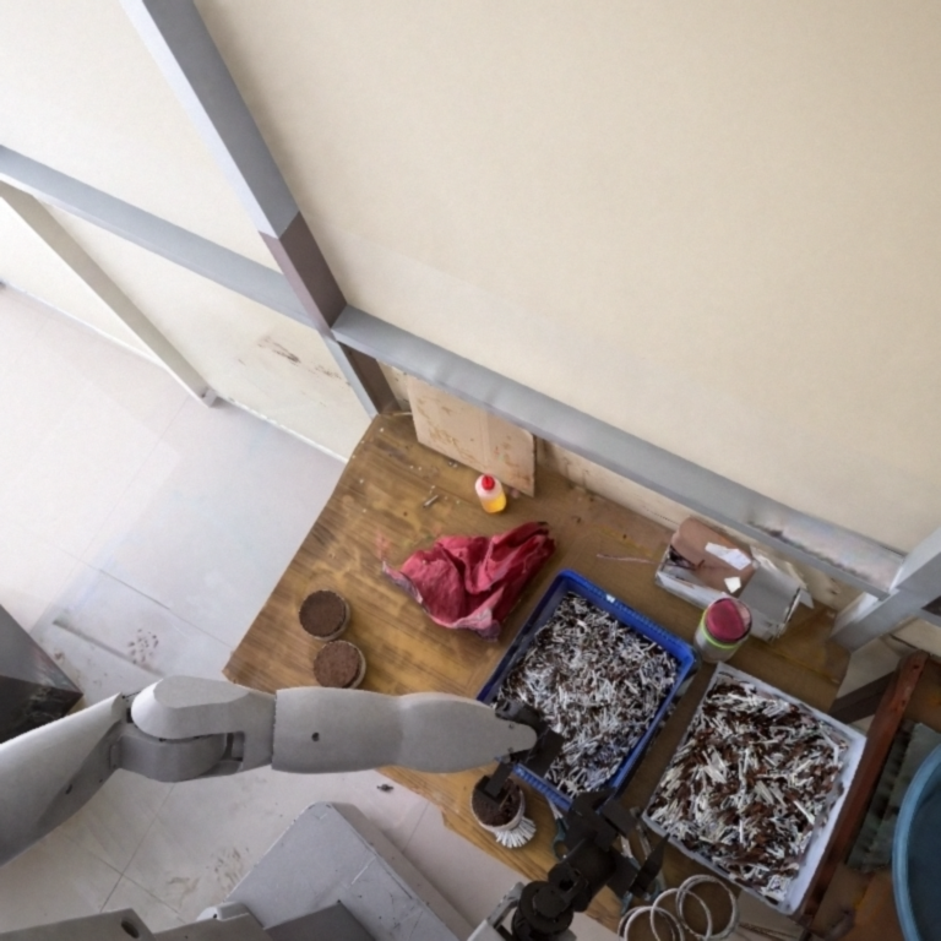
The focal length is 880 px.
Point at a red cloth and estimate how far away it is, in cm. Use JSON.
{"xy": [457, 596], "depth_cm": 148.7}
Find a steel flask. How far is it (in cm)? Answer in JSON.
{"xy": [723, 625], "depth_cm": 125.9}
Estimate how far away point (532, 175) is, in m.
0.829
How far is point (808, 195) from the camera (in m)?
0.664
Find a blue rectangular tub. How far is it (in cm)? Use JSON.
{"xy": [560, 582], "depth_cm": 144.9}
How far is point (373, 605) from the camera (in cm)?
155.2
